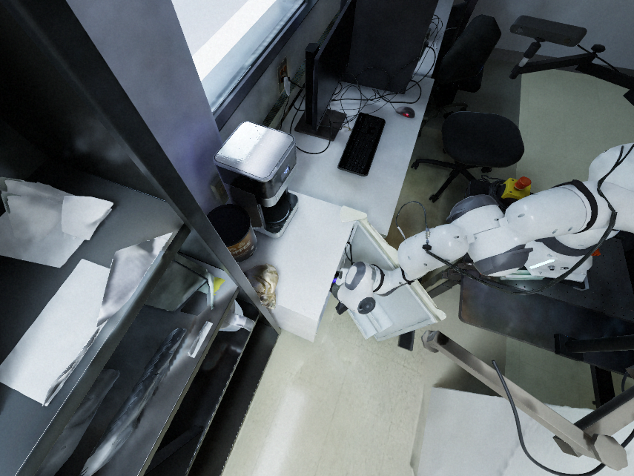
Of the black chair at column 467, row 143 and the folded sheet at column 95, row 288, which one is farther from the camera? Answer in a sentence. The black chair sits farther back.
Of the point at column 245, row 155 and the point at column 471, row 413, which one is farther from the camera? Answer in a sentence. The point at column 471, row 413 sits farther back.
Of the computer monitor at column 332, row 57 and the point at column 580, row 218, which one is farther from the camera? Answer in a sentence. The computer monitor at column 332, row 57 sits farther back.
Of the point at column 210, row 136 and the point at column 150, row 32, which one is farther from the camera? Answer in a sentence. The point at column 210, row 136 sits farther back.
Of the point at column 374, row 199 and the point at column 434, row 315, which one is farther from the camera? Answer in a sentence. The point at column 374, row 199 sits farther back.
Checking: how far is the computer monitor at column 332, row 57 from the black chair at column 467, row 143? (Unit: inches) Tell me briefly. About 45.4 in, straight-line.
